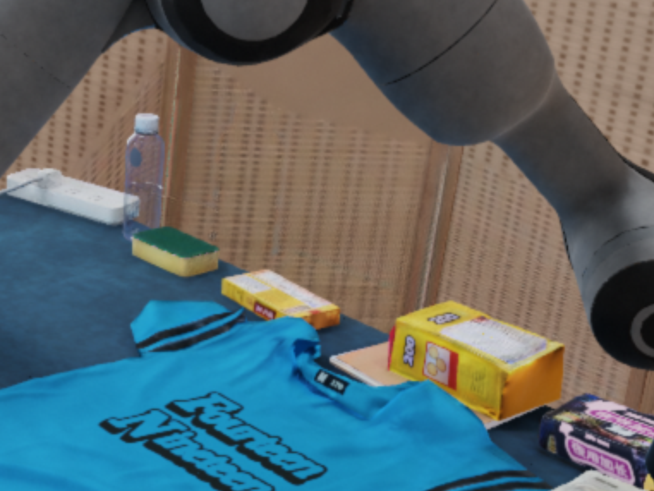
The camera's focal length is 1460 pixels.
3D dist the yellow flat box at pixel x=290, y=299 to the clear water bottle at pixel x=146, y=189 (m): 0.30
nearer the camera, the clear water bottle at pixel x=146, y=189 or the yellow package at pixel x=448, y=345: yellow package
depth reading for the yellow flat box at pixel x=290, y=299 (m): 1.82
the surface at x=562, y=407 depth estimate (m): 1.57
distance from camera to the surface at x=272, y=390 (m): 1.62
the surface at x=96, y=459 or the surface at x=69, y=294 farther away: surface at x=69, y=294
